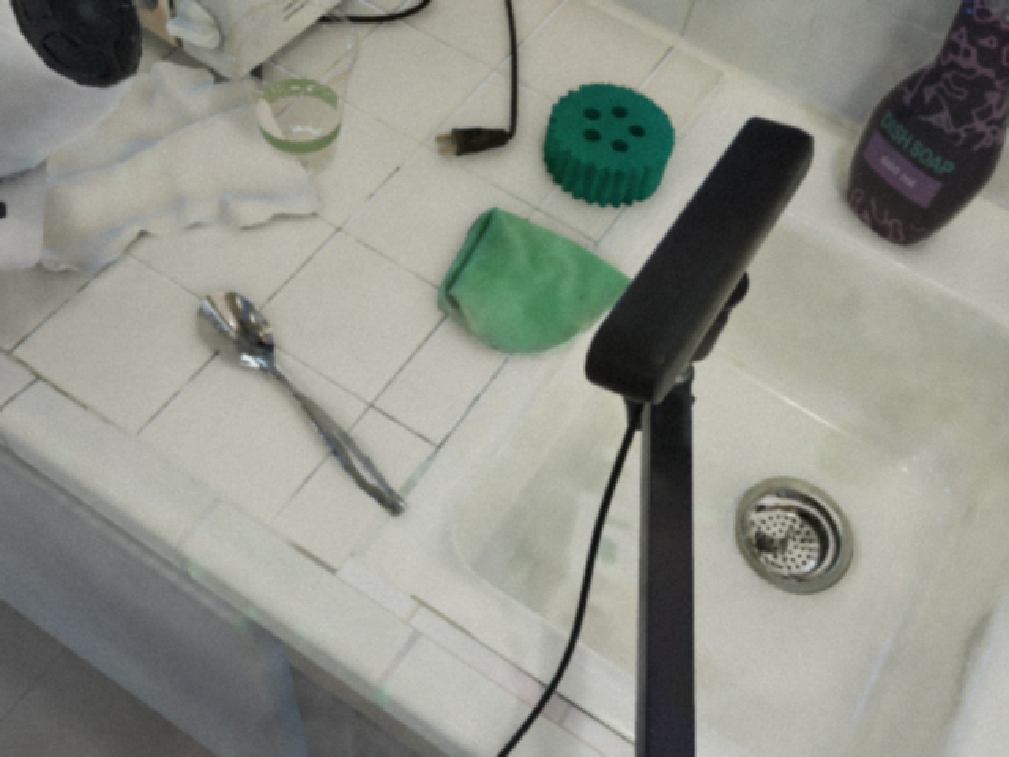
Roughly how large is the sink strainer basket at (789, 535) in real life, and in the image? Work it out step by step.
Real span ≈ 9.0 cm
Edges: (753, 497), (827, 571)
Span in the image = √((827 - 753)² + (571 - 497)²) = 105 px
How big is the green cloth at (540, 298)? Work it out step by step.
Real span ≈ 11.3 cm
Edges: (455, 256), (592, 325)
Span in the image = √((592 - 455)² + (325 - 256)²) = 153 px
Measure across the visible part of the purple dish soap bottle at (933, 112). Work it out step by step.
Real span ≈ 9.5 cm
Edges: (897, 82), (997, 165)
Span in the image = √((997 - 897)² + (165 - 82)²) = 130 px
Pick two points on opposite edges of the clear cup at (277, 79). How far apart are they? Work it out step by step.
Real span ≈ 8.0 cm
Edges: (235, 69), (345, 96)
Span in the image = √((345 - 235)² + (96 - 69)²) = 113 px
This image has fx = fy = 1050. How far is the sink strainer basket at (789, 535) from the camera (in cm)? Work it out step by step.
Depth = focal length · real span / span in the image = 1050 · 9.0 / 105 = 90.0 cm
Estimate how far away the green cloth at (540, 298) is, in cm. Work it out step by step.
Depth = focal length · real span / span in the image = 1050 · 11.3 / 153 = 77.5 cm
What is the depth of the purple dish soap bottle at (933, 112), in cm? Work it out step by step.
Depth = focal length · real span / span in the image = 1050 · 9.5 / 130 = 76.7 cm
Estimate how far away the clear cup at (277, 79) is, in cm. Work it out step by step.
Depth = focal length · real span / span in the image = 1050 · 8.0 / 113 = 74.3 cm
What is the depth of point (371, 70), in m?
0.898
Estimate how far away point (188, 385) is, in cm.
72.0
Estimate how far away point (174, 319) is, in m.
0.746
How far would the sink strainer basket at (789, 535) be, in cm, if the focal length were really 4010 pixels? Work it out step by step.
Depth = focal length · real span / span in the image = 4010 · 9.0 / 105 = 343.7 cm
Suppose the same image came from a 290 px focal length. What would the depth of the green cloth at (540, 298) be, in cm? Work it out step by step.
Depth = focal length · real span / span in the image = 290 · 11.3 / 153 = 21.4 cm
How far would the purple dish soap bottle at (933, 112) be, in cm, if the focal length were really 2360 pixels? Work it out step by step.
Depth = focal length · real span / span in the image = 2360 · 9.5 / 130 = 172.5 cm
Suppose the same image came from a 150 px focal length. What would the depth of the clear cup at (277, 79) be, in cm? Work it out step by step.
Depth = focal length · real span / span in the image = 150 · 8.0 / 113 = 10.6 cm
